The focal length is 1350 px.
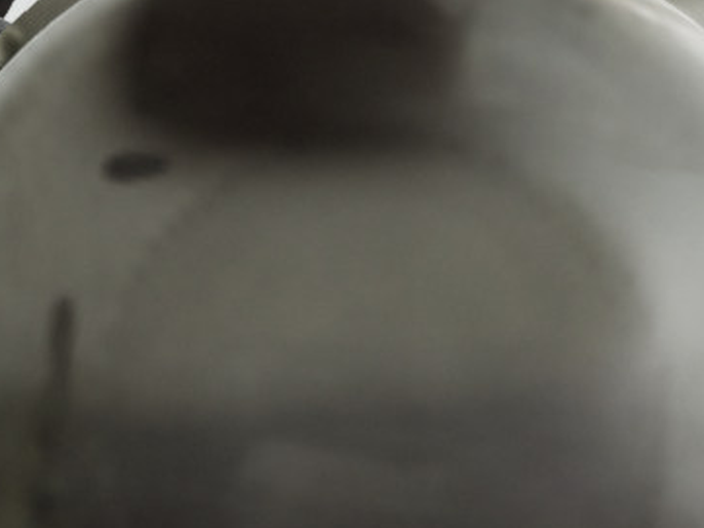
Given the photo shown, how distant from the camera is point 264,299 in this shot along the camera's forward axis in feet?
0.34

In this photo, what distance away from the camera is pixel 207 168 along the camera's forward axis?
103 mm

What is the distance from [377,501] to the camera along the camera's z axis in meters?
0.10

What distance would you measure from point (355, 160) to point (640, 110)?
23 millimetres

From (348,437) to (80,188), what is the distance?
0.092 ft

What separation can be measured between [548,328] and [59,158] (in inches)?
1.57

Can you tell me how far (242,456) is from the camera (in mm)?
101

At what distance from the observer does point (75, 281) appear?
0.337 feet

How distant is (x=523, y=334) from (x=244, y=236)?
2.2cm

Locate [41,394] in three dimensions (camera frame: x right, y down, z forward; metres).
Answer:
(-0.023, 0.010, 0.102)

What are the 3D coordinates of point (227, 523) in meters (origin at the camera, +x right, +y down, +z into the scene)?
(-0.009, 0.019, 0.101)

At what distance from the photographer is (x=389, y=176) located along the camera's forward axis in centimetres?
10.2

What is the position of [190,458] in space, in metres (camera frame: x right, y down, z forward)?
(-0.012, 0.015, 0.101)

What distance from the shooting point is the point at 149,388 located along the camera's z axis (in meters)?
0.10

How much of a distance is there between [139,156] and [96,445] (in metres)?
0.02

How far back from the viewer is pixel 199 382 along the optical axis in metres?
0.10

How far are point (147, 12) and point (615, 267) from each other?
0.139ft

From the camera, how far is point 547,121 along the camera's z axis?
10.3 centimetres
